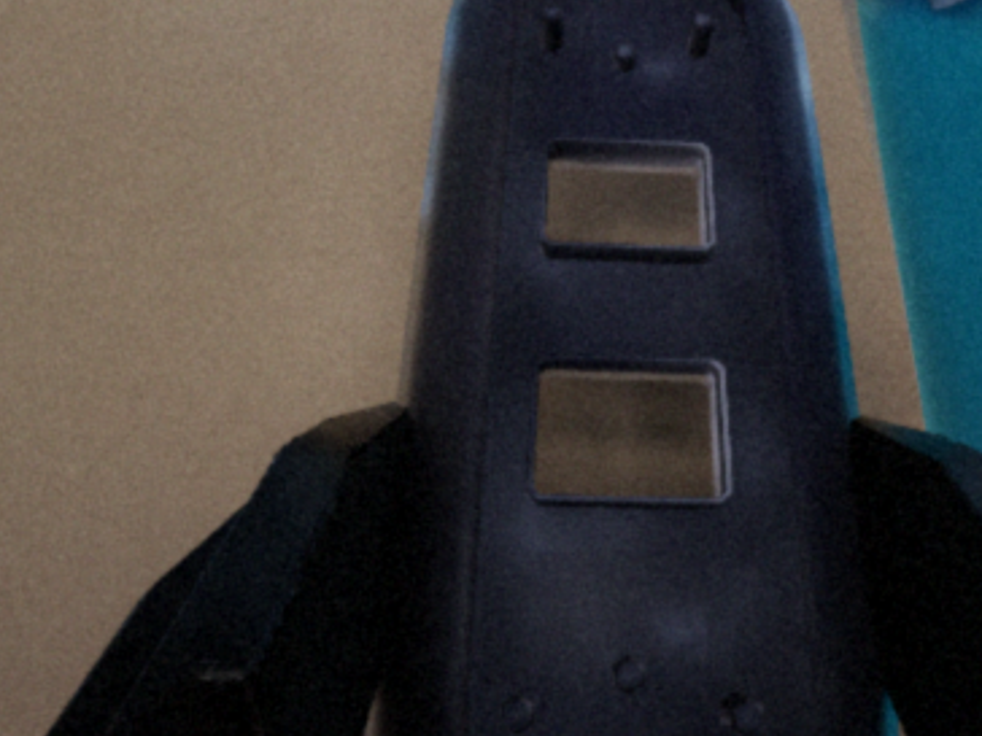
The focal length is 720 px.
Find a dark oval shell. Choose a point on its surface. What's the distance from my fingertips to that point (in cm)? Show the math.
Where the fingertips would meet: pixel (625, 419), depth ≈ 10.2 cm
Dark oval shell: pixel (613, 653), depth ≈ 8.9 cm
Forward = object depth - fingertip depth = 8.9 - 10.2 = -1.3 cm
Right of the fingertips ≈ -0.2 cm
Down from the fingertips ≈ 2.7 cm
Straight-line distance = √(forward² + right² + down²) = √((-1.3)² + (-0.2)² + 2.7²) = 3.0 cm
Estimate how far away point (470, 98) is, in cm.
10.8
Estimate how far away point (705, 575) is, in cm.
9.4
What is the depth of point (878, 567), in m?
0.083
